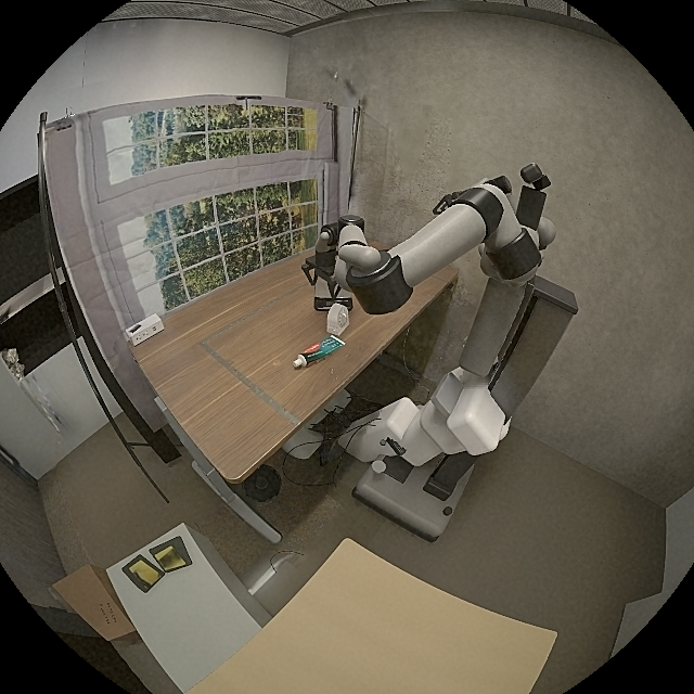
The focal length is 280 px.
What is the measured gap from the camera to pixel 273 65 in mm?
1216

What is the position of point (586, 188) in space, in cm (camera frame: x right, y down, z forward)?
(111.5, -74.1, 82.4)

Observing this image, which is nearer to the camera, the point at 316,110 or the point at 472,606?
the point at 472,606

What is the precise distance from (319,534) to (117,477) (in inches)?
49.21

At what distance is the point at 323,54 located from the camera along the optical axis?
3.702 feet

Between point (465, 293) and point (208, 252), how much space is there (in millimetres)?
1352

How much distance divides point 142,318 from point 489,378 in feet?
4.088

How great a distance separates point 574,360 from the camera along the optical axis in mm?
1238

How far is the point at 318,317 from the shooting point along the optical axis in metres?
1.004

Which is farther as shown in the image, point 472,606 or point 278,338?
point 278,338

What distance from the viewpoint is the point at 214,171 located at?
0.875 meters

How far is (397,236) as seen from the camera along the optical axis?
5.263 ft

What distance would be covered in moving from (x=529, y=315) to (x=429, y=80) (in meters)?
1.381

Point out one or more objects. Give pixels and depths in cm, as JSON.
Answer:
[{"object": "white timer", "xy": [337, 317], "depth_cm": 89.1}, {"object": "white box", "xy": [148, 325], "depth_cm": 83.1}]

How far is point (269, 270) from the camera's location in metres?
1.286

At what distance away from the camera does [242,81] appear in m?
1.152

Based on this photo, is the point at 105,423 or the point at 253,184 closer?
the point at 253,184

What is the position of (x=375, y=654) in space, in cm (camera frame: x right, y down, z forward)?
(7.0, 75.2, 38.8)
